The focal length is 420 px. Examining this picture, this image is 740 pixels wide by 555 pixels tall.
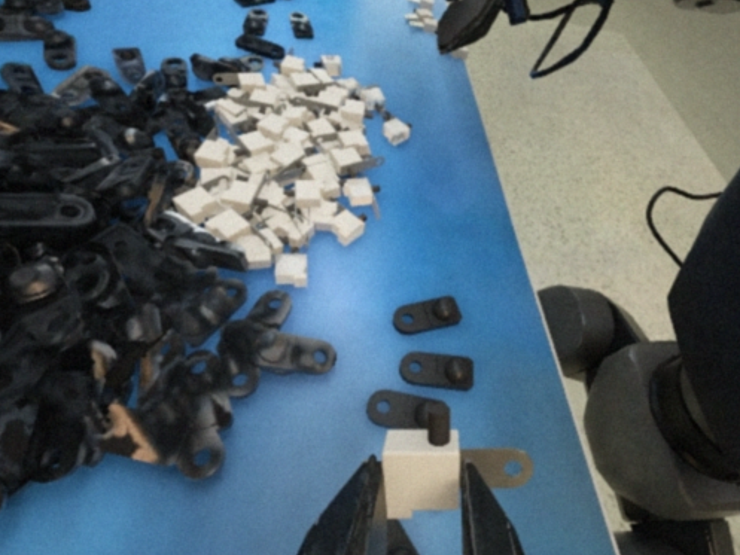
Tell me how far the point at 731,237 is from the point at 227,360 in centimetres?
27.1

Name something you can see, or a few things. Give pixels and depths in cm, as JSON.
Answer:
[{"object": "white insert", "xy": [428, 469], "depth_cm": 9.1}, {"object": "loose black housing", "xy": [18, 73], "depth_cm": 34.9}]

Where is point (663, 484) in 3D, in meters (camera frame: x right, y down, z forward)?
(0.212, 0.149, 0.272)

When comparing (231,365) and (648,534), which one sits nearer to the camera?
(231,365)

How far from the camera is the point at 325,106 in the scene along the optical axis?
13.59 inches

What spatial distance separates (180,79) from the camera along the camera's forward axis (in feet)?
1.182

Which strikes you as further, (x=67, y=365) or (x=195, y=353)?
(x=195, y=353)

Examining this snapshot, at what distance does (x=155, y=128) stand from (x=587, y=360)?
1.372 feet

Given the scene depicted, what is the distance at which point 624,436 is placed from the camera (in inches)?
12.00

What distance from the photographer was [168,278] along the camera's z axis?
245mm

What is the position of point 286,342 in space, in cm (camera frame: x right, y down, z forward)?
(-3.9, 3.3, 22.9)

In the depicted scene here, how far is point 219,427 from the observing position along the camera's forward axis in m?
0.217

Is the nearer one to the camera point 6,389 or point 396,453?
point 396,453

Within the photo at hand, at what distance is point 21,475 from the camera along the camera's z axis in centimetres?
19.7

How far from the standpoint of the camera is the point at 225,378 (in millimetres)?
232

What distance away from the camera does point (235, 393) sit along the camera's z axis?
228 millimetres

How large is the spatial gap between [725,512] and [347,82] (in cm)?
45.3

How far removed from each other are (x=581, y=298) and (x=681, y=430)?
15.3cm
